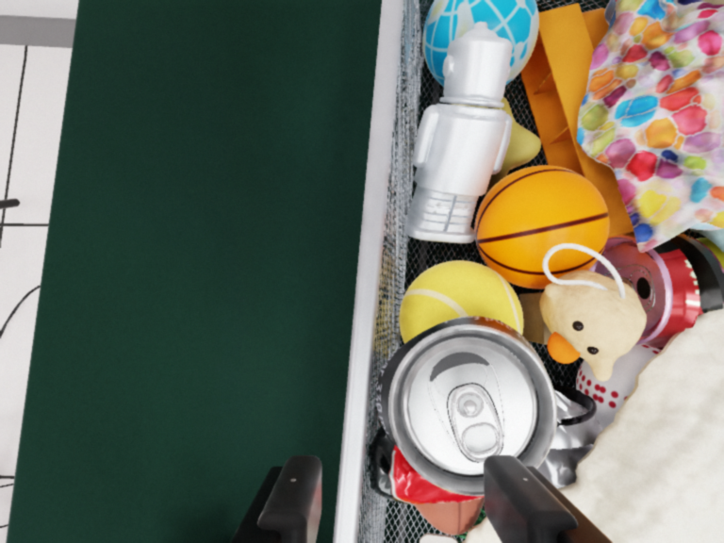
The camera depth at the mesh bin seen at (384, 87) is 0.160 m.
The camera depth at the beige plush seen at (613, 318) is 0.156 m.
The camera depth at the spot at pixel (226, 198) is 0.237 m.
The camera depth at the spot at pixel (126, 467) is 0.225 m.
The camera depth at the spot at pixel (418, 502) is 0.151 m.
The camera depth at the spot at pixel (314, 399) is 0.227 m.
